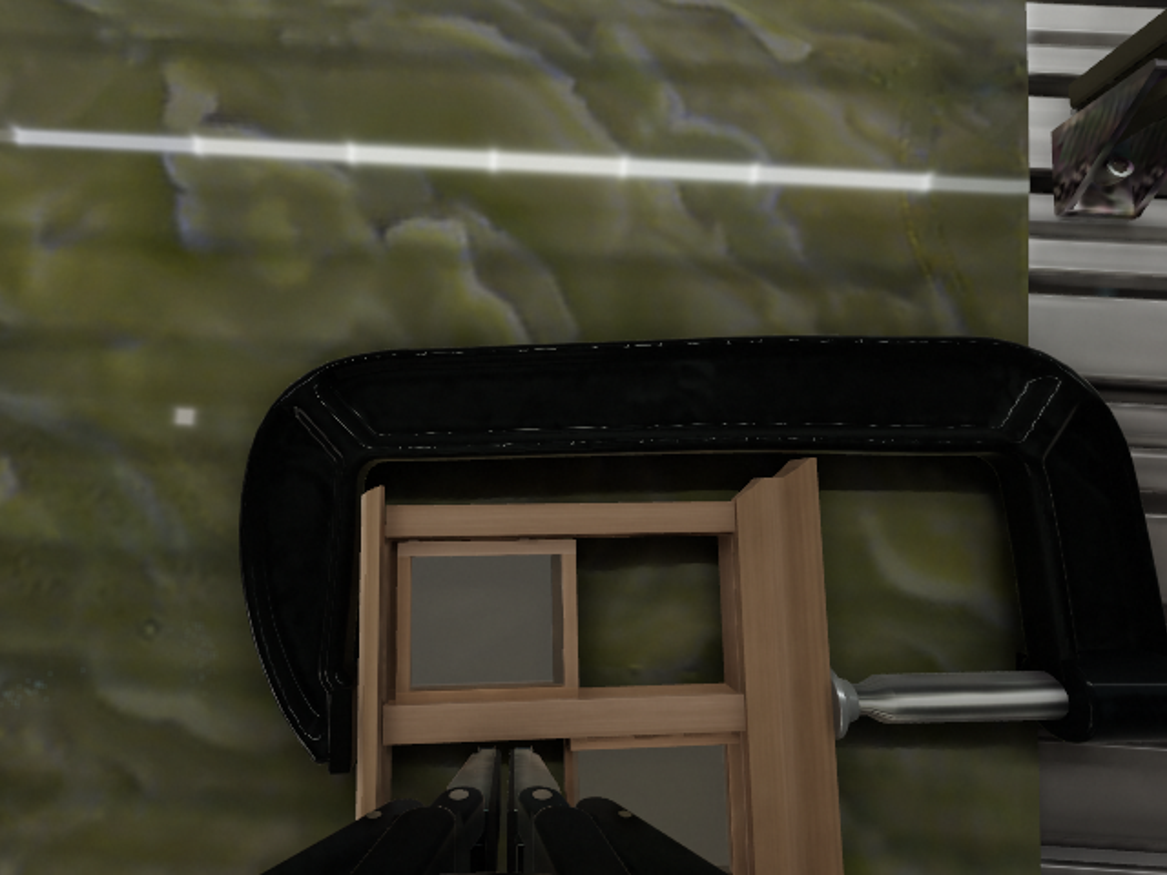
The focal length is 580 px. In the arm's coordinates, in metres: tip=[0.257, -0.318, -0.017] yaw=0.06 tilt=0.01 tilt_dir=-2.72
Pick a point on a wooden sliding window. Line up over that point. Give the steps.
Wooden sliding window: pixel (471, 673)
Going straight down, the gripper lands at: (509, 731)
Offset right in the picture ≈ -0.012 m
Offset up in the picture ≈ 0.025 m
Picture right, in the arm's axes = (cos(yaw), sin(yaw)) = (cos(0.06), sin(0.06)) = (0.998, 0.060)
Picture up, in the arm's axes = (-sin(yaw), cos(yaw)) = (-0.060, 0.998)
Move = offset right × picture right + offset up × picture up = -0.012 × (0.998, 0.060) + 0.025 × (-0.060, 0.998) = (-0.013, 0.024) m
New position = tip + move = (0.257, -0.318) + (-0.013, 0.024) = (0.244, -0.294) m
Distance to move = √((-0.013)² + 0.024²) = 0.027 m
Already lined up (within 0.02 m)? 0.027 ≥ 0.02, so no
